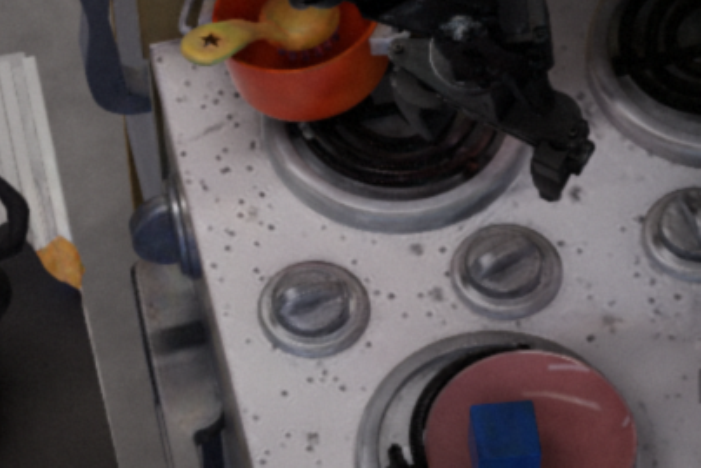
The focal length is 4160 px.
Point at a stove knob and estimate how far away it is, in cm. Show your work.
Pixel: (312, 294)
Edge pixels: (271, 301), (349, 301)
Size in the image = 349 − 271 = 78 px
Real size ≈ 3.7 cm
Depth = focal length × real size ÷ size in the image = 4160 × 3.7 ÷ 78 = 197.3 cm
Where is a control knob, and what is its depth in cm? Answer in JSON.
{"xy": [148, 223], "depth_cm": 210.3}
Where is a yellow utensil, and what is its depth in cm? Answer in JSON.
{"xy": [232, 33], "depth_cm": 203.3}
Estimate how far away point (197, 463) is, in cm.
212.2
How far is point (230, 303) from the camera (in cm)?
202.0
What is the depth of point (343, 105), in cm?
204.2
